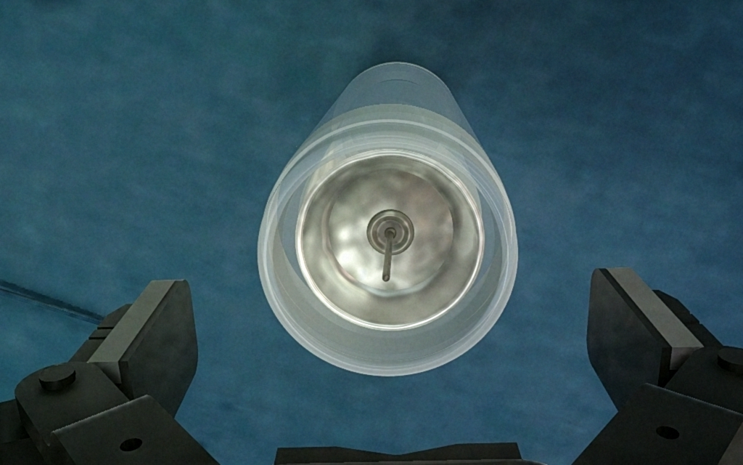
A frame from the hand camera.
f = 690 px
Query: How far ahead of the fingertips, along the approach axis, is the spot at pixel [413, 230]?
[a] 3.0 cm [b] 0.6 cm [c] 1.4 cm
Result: [a]
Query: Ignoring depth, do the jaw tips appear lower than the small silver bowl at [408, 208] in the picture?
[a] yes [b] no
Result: [a]
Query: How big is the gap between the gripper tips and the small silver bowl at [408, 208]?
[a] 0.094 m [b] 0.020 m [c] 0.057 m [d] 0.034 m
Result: [d]
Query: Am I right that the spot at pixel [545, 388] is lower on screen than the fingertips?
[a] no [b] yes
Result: [b]
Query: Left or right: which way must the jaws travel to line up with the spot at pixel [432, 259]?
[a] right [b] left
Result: [a]
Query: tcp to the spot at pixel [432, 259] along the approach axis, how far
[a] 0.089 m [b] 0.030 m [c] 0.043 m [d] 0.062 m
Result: [b]
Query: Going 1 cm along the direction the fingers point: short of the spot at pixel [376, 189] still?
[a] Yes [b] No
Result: [a]
